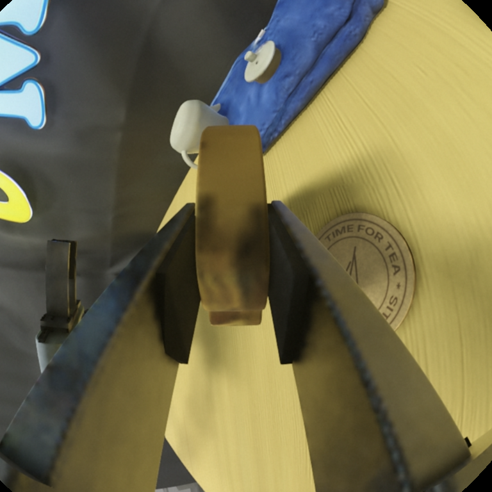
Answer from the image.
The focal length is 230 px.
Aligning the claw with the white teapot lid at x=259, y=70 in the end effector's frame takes 27 millimeters right and 129 millimeters up.
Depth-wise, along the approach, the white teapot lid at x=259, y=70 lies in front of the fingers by 181 millimeters.
